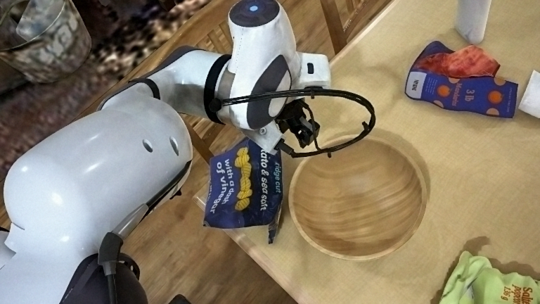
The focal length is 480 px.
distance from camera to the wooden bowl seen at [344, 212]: 108.1 cm
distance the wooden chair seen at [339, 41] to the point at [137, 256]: 121.5 cm
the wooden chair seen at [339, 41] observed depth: 162.6 cm
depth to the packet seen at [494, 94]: 107.7 cm
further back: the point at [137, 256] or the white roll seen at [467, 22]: the point at [137, 256]
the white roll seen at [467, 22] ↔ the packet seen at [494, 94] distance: 22.2 cm
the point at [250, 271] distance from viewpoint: 189.4 cm
